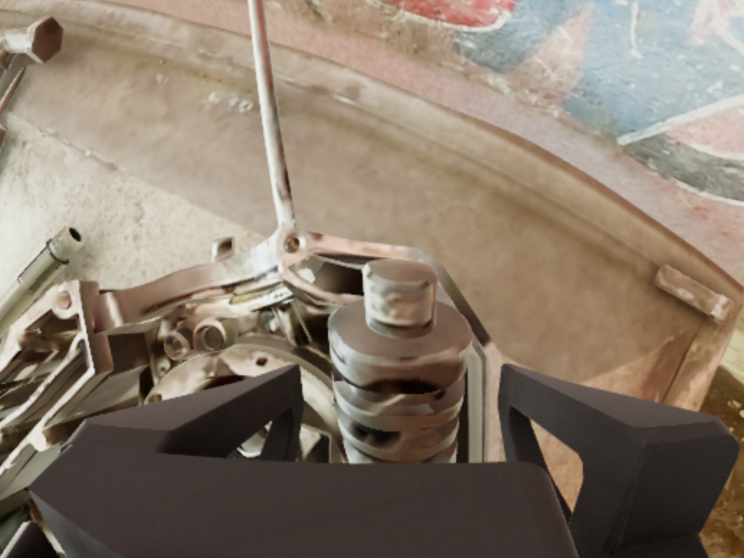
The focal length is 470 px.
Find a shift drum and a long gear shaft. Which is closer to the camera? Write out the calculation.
Shift drum: pixel (422, 358), depth: about 11.3 cm
Long gear shaft: pixel (53, 255), depth: about 22.1 cm
Compare the depths: 11.3 < 22.1
Closer: shift drum
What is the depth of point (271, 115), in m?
0.175
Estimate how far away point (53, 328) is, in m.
0.163
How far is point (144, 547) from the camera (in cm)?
4.6
